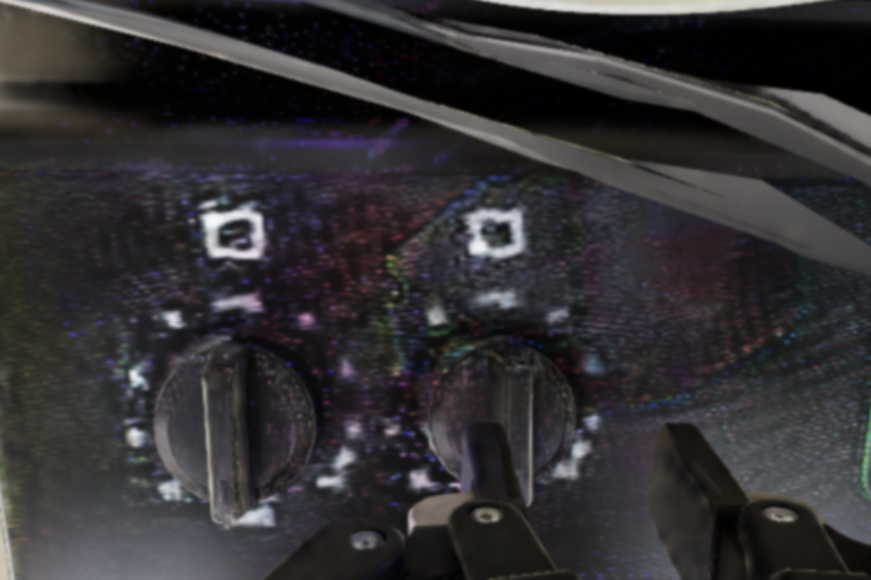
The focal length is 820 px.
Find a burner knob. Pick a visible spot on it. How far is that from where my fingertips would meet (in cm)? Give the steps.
Where the fingertips would meet: at (574, 465), depth: about 17.1 cm
Burner knob: at (263, 412), depth: about 21.8 cm
Ahead = object depth - fingertip depth = 21.8 - 17.1 = 4.7 cm
Right of the fingertips: about -7.5 cm
Down from the fingertips: about -0.9 cm
Total distance = sqrt(ahead^2 + right^2 + down^2) = sqrt(4.7^2 + (-7.5)^2 + (-0.9)^2) = 8.9 cm
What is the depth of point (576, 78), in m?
0.085
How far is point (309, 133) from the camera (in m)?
0.223
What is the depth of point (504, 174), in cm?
23.2
